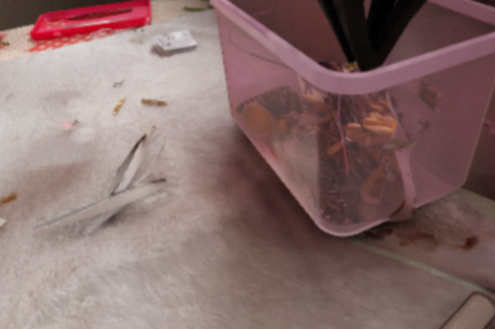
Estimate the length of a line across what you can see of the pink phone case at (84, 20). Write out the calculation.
Actual span ~ 15.6 cm
Endpoints: (32, 28), (151, 11)
Apparent span = sqrt((151 - 32)**2 + (28 - 11)**2) = 120 px
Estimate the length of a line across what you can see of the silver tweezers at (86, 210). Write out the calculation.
Actual span ~ 8.3 cm
Endpoints: (33, 229), (166, 182)
Apparent span = sqrt((166 - 33)**2 + (229 - 182)**2) = 141 px
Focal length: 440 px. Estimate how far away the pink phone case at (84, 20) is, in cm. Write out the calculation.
Distance from the camera = focal length * actual span / apparent span = 440 * 15.6 / 120 = 57.2 cm
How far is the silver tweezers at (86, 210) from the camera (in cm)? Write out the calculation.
Distance from the camera = focal length * actual span / apparent span = 440 * 8.3 / 141 = 25.9 cm
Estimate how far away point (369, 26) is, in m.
0.259
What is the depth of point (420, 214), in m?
0.260
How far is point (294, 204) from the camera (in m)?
0.275
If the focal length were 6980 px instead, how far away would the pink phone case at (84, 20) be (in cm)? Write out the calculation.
Distance from the camera = focal length * actual span / apparent span = 6980 * 15.6 / 120 = 907.4 cm
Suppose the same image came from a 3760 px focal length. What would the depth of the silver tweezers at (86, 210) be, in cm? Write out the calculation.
Distance from the camera = focal length * actual span / apparent span = 3760 * 8.3 / 141 = 221.3 cm
